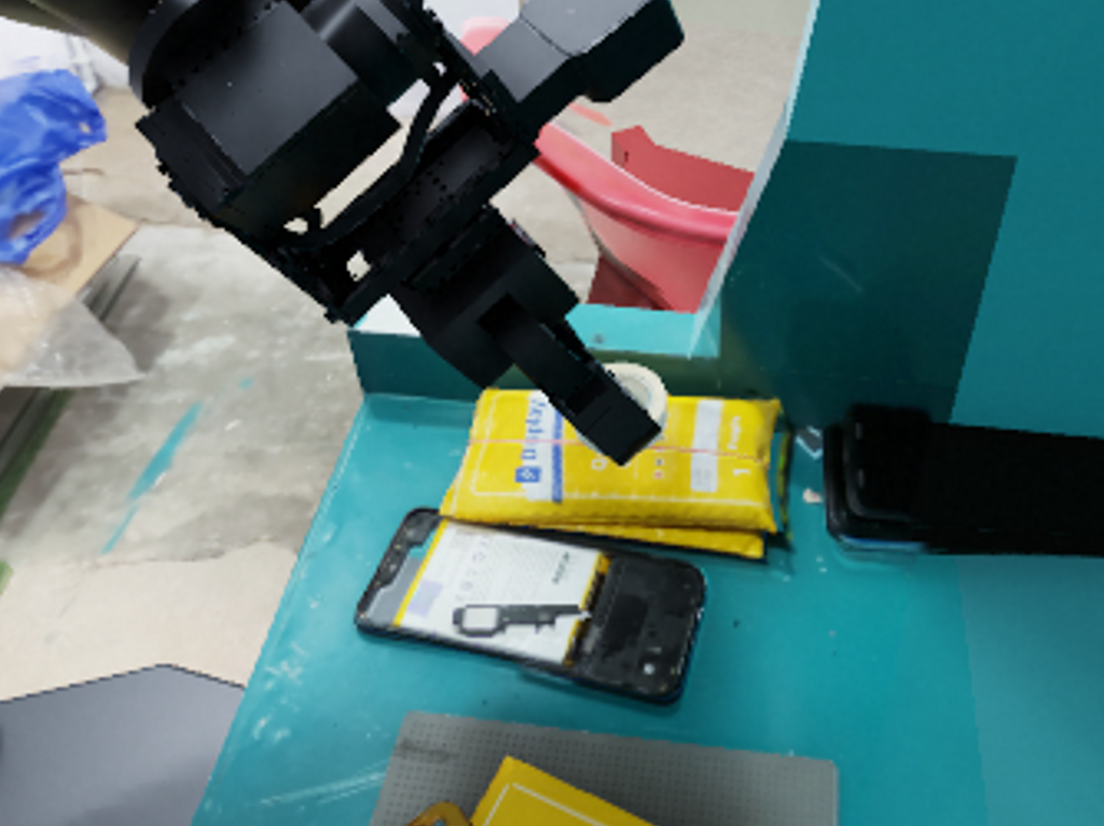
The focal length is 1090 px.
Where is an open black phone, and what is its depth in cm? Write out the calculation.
Location: (636, 619)
Edge pixels: (380, 564), (693, 634)
Size in pixels = sqrt((693 - 380)**2 + (634 - 564)**2) = 321 px
Physical size ~ 16.3 cm
Distance from the camera = focal length * physical size / size in pixels = 1090 * 16.3 / 321 = 55.3 cm
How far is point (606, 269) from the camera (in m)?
1.079
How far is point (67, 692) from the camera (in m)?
0.878
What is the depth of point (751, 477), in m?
0.566
